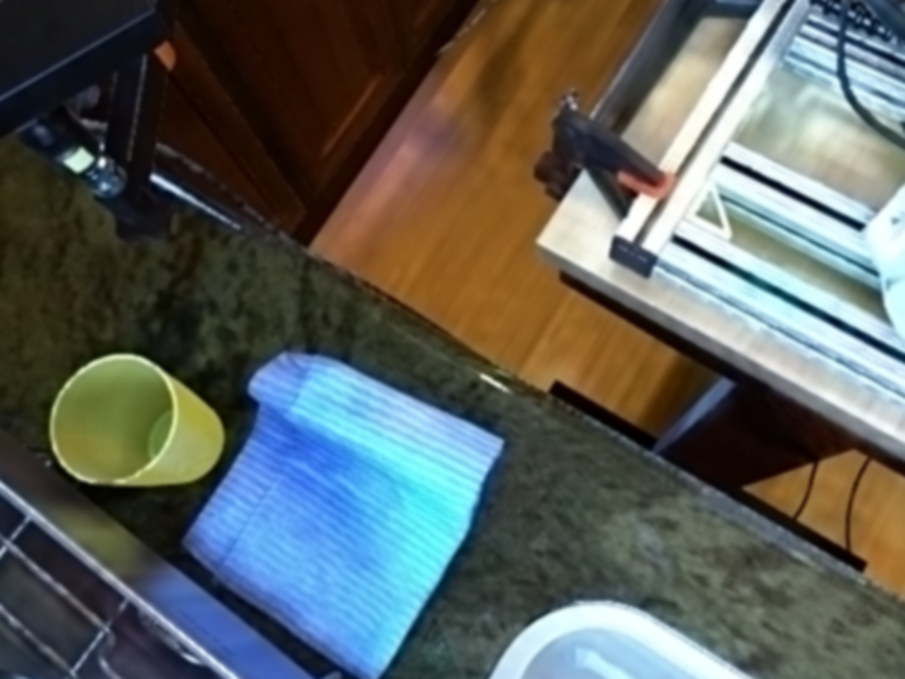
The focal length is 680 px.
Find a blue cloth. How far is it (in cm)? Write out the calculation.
Position in the image: (291, 521)
Edges: (279, 623), (392, 388)
Span in pixels = √((392 - 279)² + (623 - 388)²) = 261 px
True span ≈ 16.7 cm
Depth = focal length × true span / span in pixels = 680 × 16.7 / 261 = 43.5 cm
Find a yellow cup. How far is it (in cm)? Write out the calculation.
Position in the image: (114, 418)
Edges: (137, 357), (137, 485)
Span in pixels = 485 - 357 = 128 px
True span ≈ 7.6 cm
Depth = focal length × true span / span in pixels = 680 × 7.6 / 128 = 40.4 cm
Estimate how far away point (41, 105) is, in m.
0.300
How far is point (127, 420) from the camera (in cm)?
45.4
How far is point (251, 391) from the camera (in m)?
0.434
